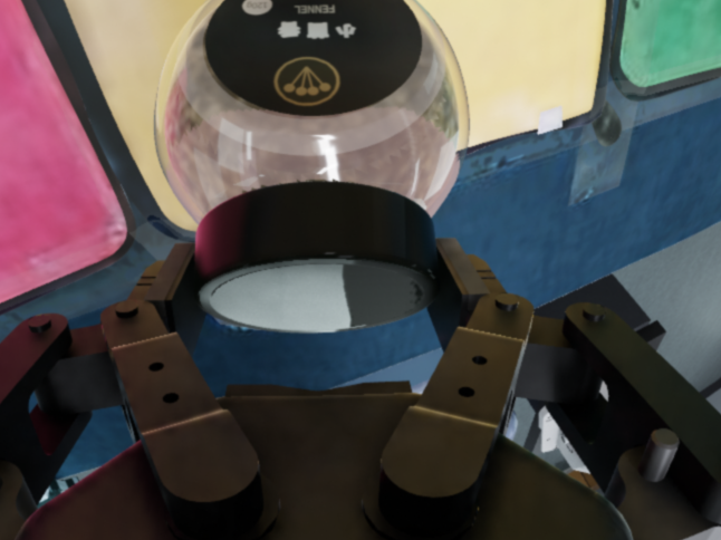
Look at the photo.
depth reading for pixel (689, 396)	3.3 inches
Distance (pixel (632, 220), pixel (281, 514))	18.1 inches
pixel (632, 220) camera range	17.5 inches
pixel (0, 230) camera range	9.4 inches
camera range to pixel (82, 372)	4.0 inches
